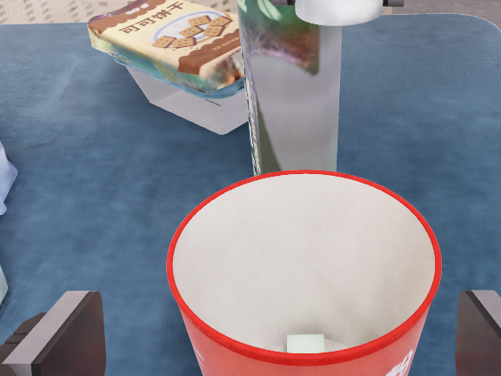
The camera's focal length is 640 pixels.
Q1. sideways and vertical correction to aim the gripper at the spot at (x=237, y=67) (cm)? Roughly is fine. Number only. Count right and up as positive.
A1. [-3, 5]

Q2. Say which of the spot at (x=421, y=295) and the spot at (x=222, y=299) is closer to the gripper's fingertips.
A2. spot at (x=421, y=295)

Q3. What's the forward offset of the spot at (x=237, y=67) from the fingertips along the tool axis (cm)? Roughly is fine. Number only.
A3. 36

